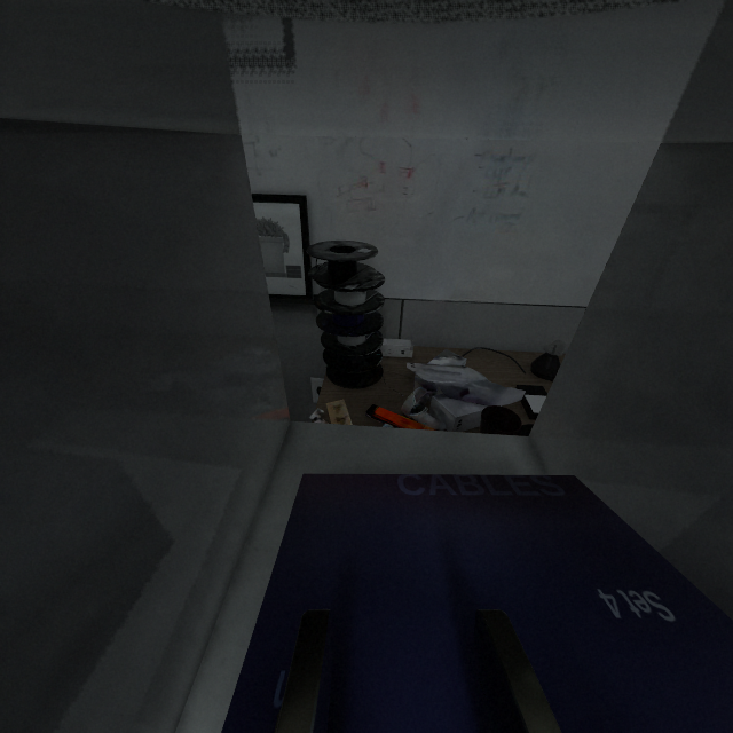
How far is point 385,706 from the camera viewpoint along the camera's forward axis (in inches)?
3.67

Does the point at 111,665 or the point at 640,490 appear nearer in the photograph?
the point at 111,665

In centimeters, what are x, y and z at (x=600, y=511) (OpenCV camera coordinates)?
(12.8, 7.9, 17.5)

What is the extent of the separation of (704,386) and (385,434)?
10.55 inches

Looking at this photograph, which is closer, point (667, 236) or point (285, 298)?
point (667, 236)

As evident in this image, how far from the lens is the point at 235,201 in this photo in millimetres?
223

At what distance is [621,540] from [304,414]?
4.746 feet

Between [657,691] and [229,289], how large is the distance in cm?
27.0

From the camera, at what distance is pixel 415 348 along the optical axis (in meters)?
1.246

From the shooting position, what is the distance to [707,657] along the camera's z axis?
106 millimetres

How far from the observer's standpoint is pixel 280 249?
3.468ft

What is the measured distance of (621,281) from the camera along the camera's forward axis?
0.793 ft

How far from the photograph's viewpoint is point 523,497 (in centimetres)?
18.5

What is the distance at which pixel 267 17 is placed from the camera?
12 millimetres

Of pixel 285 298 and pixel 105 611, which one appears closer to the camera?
pixel 105 611

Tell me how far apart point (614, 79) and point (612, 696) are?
0.152 metres

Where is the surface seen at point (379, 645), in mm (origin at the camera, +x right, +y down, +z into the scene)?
(4, 95, 109)
